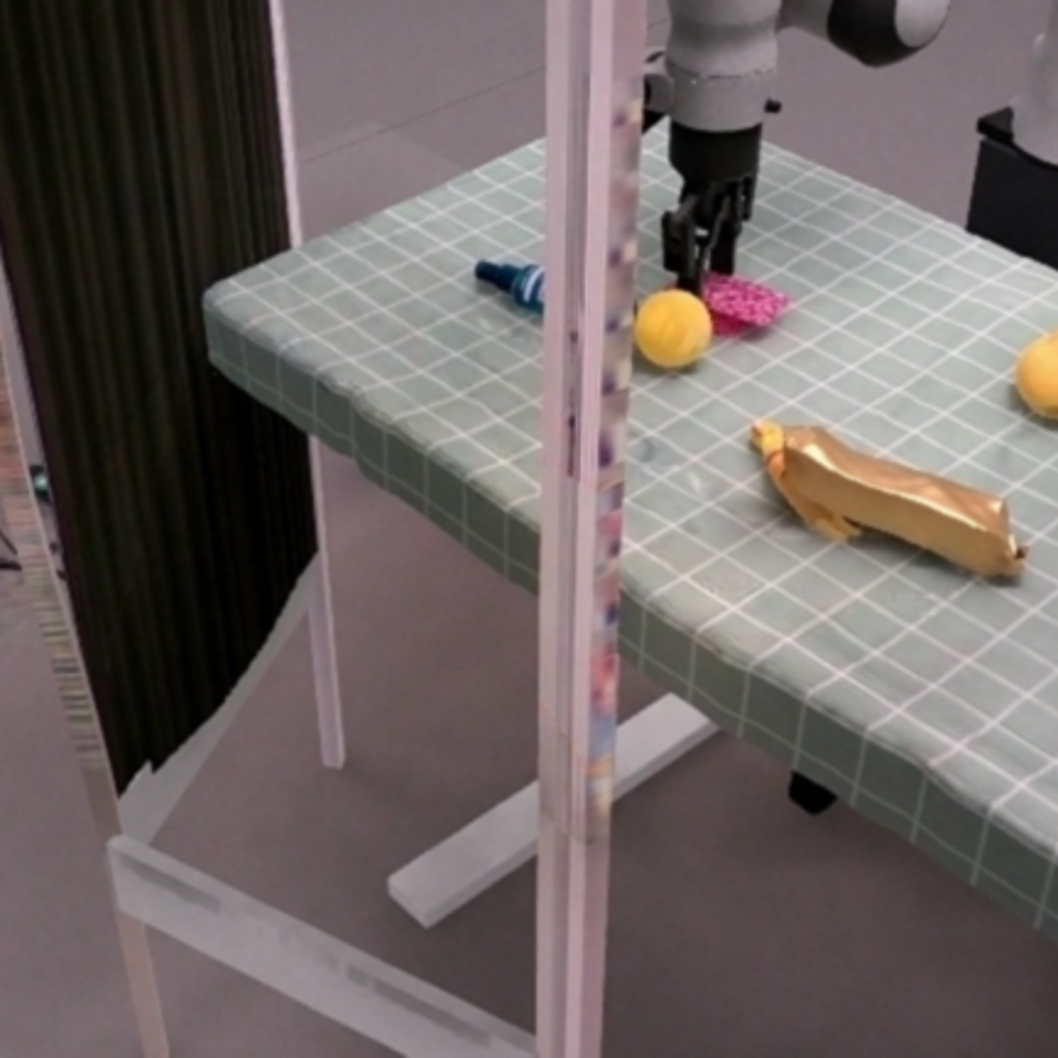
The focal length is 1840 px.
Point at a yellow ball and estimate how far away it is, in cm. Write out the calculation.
Pixel: (662, 339)
Opposite edges: (673, 292), (673, 366)
Size in the image = 366 - 292 = 74 px
Physical size ≈ 6.1 cm
Distance from the camera = focal length * physical size / size in the image = 1840 * 6.1 / 74 = 151.7 cm
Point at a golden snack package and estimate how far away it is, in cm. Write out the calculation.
Pixel: (831, 468)
Opposite edges: (783, 448), (1028, 552)
Size in the image = sqrt((1028 - 783)^2 + (552 - 448)^2) = 266 px
Physical size ≈ 18.4 cm
Distance from the camera = focal length * physical size / size in the image = 1840 * 18.4 / 266 = 127.3 cm
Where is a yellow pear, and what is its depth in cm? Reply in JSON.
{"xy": [1054, 390], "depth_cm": 143.7}
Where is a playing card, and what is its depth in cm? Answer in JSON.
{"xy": [716, 285], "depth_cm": 159.3}
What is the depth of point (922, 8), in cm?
137.4
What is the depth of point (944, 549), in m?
1.31
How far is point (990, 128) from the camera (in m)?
1.85
